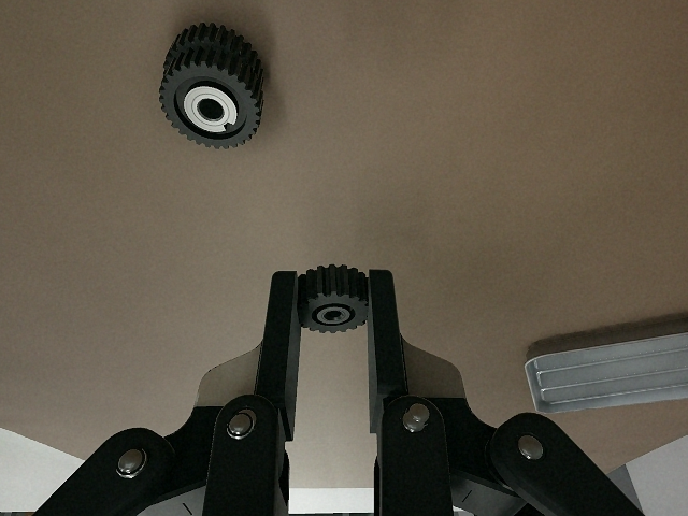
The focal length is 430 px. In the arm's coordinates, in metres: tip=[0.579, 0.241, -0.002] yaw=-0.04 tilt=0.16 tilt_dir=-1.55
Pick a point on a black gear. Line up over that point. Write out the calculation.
Black gear: pixel (202, 76)
Going straight down, the gripper lands at: (334, 123)
Error right in the picture ≈ -0.041 m
Error up in the picture ≈ 0.030 m
Picture right, in the arm's axes = (cos(yaw), sin(yaw)) = (cos(-0.04), sin(-0.04)) = (0.999, -0.040)
Picture up, in the arm's axes = (-sin(yaw), cos(yaw)) = (0.040, 0.999)
Move = error right · picture right + error up · picture up = -0.041 · (0.999, -0.040) + 0.030 · (0.040, 0.999) = (-0.040, 0.032) m
Goal = tip + move = (0.579, 0.241) + (-0.040, 0.032) = (0.539, 0.273) m
Distance to move = √((-0.040)² + 0.032²) = 0.051 m
Lined up already (within 0.02 m)? 0.051 ≥ 0.02, so no
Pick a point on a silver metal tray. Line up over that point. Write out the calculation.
Silver metal tray: pixel (552, 378)
Going straight down, the gripper lands at: (334, 123)
Error right in the picture ≈ 0.183 m
Error up in the picture ≈ -0.255 m
Picture right, in the arm's axes = (cos(yaw), sin(yaw)) = (cos(-0.04), sin(-0.04)) = (0.999, -0.040)
Picture up, in the arm's axes = (-sin(yaw), cos(yaw)) = (0.040, 0.999)
Move = error right · picture right + error up · picture up = 0.183 · (0.999, -0.040) + (-0.255) · (0.040, 0.999) = (0.173, -0.262) m
Goal = tip + move = (0.579, 0.241) + (0.173, -0.262) = (0.752, -0.021) m
Distance to move = √(0.173² + (-0.262)²) = 0.314 m
Lined up already (within 0.02 m)? 0.314 ≥ 0.02, so no
